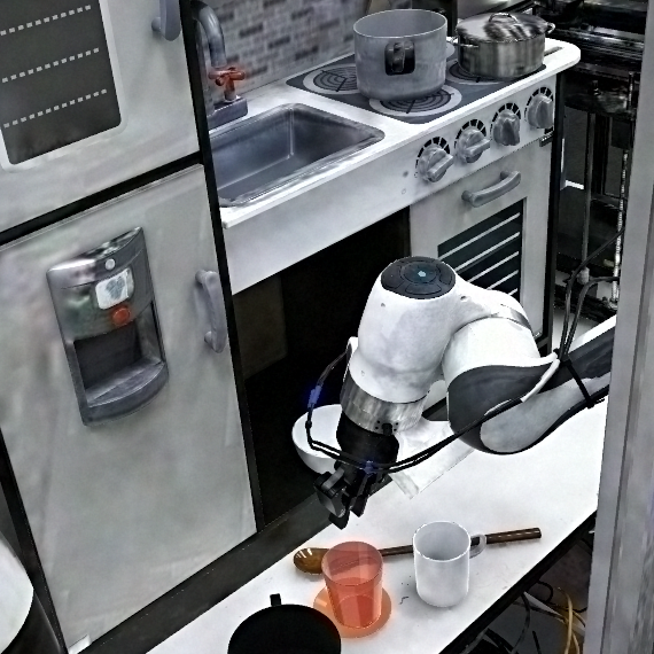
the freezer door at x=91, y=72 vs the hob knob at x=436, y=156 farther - the hob knob
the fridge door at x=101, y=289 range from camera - 1.01 m
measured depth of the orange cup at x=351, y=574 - 1.33 m
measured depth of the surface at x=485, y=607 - 1.32 m
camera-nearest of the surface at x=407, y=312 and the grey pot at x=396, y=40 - the surface at x=407, y=312
